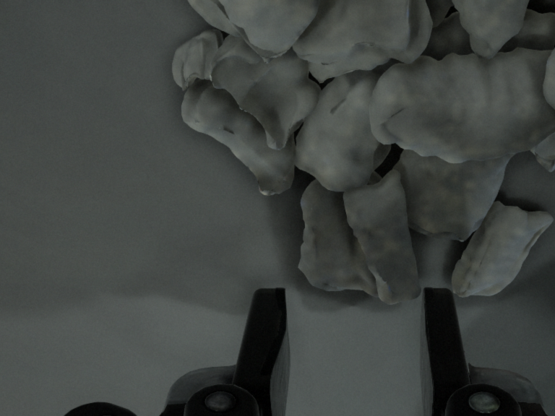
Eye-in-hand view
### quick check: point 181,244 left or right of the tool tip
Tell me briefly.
I'd say left.

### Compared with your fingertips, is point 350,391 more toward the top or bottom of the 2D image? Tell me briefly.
Point 350,391 is nearer the bottom of the 2D image than the fingertips.

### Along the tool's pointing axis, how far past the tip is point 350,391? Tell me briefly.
23 mm ahead.

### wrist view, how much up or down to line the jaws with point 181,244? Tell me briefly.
Moving 14 mm up aligns it.

